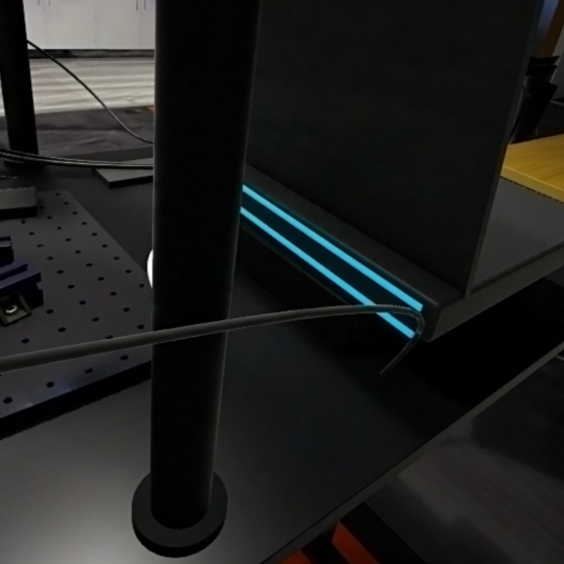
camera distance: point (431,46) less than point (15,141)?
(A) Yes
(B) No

(A)

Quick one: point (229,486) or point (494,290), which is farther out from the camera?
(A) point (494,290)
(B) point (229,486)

(A)

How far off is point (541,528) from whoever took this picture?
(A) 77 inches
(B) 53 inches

(B)

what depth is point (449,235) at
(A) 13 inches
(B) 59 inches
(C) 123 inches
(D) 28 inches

(A)

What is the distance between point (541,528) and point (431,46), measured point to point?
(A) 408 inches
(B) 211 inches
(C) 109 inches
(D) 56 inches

(D)

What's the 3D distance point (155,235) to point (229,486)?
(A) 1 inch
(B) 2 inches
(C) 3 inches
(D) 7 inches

(D)

